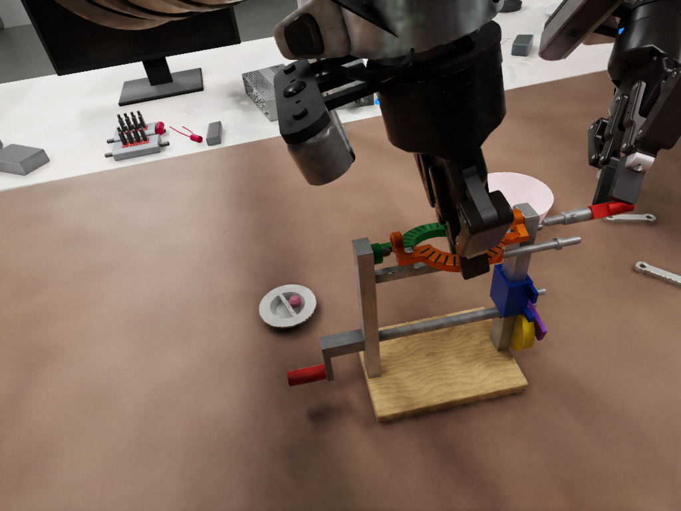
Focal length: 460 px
[request] What's the depth to the light grey round disc at (269, 308), in cm?
[reply] 59.5 cm.
[request] What distance separates the slider at (503, 291) from the camera, in cm?
[reply] 44.9 cm.
[request] The slider at (503, 291) is how far from the red-handled metal pin at (592, 213), in cm?
[reply] 10.4 cm.
